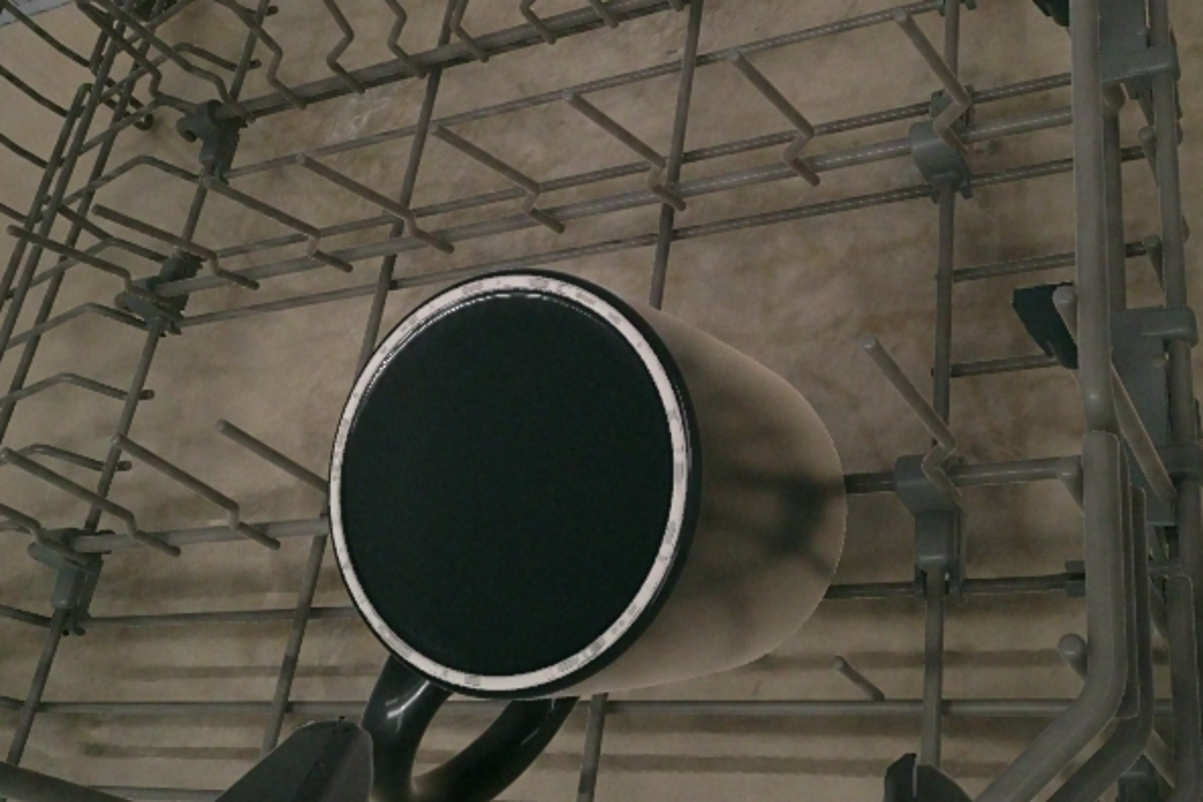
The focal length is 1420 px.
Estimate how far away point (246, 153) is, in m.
0.631
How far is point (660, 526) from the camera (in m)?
0.256
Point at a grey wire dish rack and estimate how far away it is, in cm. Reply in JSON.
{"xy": [1116, 384], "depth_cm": 23.8}
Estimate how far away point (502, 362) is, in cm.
27.9
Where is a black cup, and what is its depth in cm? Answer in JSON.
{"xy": [577, 528], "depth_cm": 26.5}
